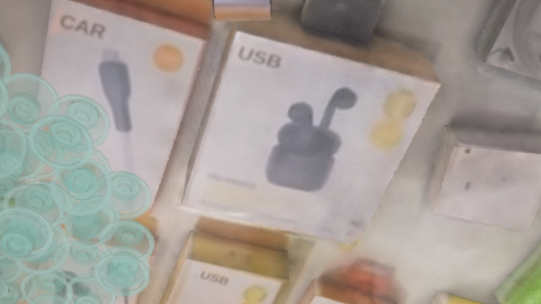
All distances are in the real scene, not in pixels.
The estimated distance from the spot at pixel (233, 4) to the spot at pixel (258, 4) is 5 millimetres.
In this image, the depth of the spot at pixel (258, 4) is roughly 128 millimetres.
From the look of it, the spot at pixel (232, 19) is 132 millimetres from the camera.
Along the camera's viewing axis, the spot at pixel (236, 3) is 128 millimetres out.
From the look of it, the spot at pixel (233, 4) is 128 millimetres from the camera.
